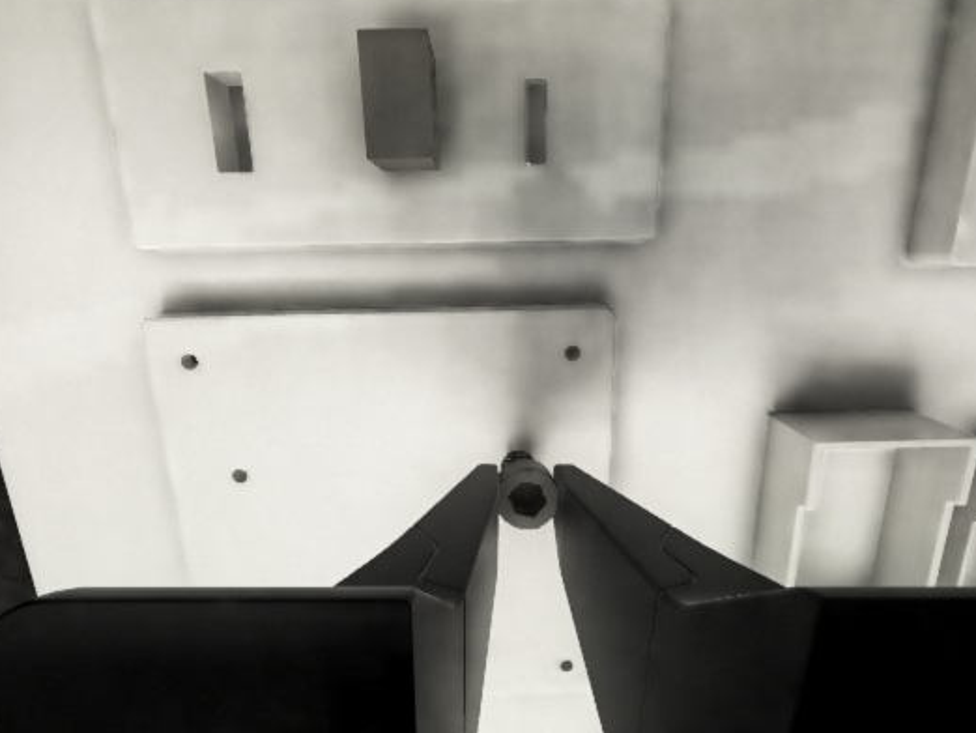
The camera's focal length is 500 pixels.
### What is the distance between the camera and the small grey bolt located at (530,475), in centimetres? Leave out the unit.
10.0

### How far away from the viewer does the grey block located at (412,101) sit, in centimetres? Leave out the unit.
9.0

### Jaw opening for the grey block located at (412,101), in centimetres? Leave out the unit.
1.4

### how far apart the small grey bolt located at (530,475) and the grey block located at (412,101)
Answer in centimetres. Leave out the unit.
7.3

